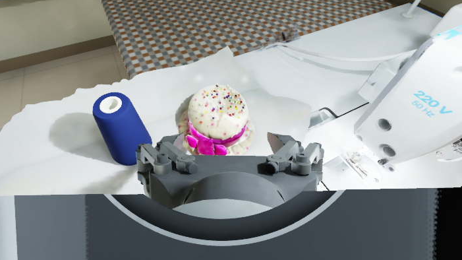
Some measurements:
Question: Is point x=385, y=115 beyond where the jaws end up after a 2 inches advance along their pointing direction? Return JSON.
Answer: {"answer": false}

Question: Side of point x=385, y=115 with respect to the end effector: left or right? Return JSON.
Answer: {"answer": "right"}

Question: I need the approach-axis distance from the fingertips to the navy thread cone at x=122, y=141. [inches] Return JSON.
Answer: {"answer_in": 1.1}

Question: Give the fingertip-relative position of point x=240, y=100, gripper frame. [inches] Return JSON. Use signs: + is right and up and forward.
Answer: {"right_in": 1.0, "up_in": 0.9, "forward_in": 3.5}

